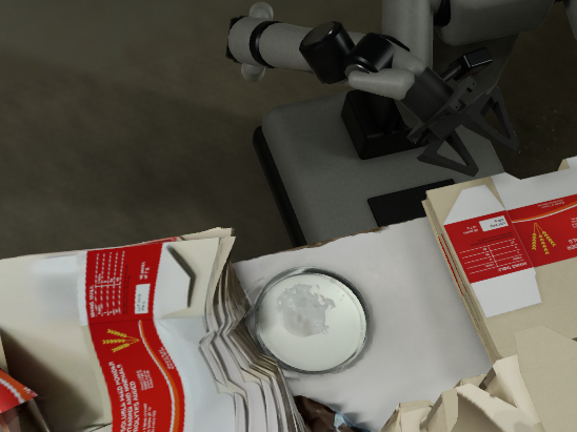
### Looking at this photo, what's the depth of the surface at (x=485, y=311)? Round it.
147cm

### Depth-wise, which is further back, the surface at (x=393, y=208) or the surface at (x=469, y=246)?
The surface at (x=393, y=208)

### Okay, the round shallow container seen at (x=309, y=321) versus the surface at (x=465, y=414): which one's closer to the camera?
The surface at (x=465, y=414)

